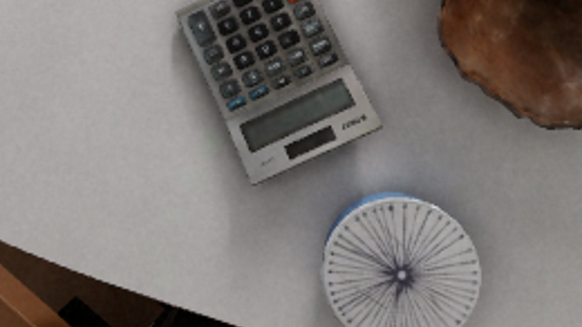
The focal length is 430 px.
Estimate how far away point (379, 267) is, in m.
0.29
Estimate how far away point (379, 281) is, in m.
0.29
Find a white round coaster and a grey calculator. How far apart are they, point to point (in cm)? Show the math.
White round coaster: pixel (386, 283), depth: about 28.8 cm
Grey calculator: pixel (269, 36), depth: about 31.1 cm
Difference across the image: about 18.3 cm
Depth difference = 31.1 - 28.8 = 2.3 cm
Straight-line distance = sqrt(difference across the image^2 + depth difference^2) = sqrt(18.3^2 + 2.3^2) = 18.4 cm
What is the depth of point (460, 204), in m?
0.32
